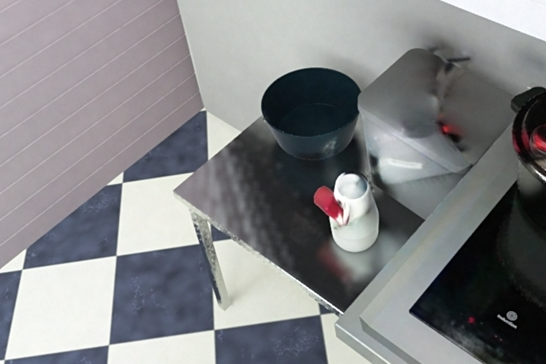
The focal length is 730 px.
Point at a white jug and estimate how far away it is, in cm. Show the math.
Position in the image: (357, 207)
Endpoints: (336, 181), (370, 246)
Apparent size = √((370 − 336)² + (246 − 181)²) = 73 px
True size ≈ 18.3 cm
Depth = focal length × true size / apparent size = 730 × 18.3 / 73 = 183.0 cm
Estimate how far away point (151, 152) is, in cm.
292.3
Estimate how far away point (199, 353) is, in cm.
224.5
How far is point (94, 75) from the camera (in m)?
2.560
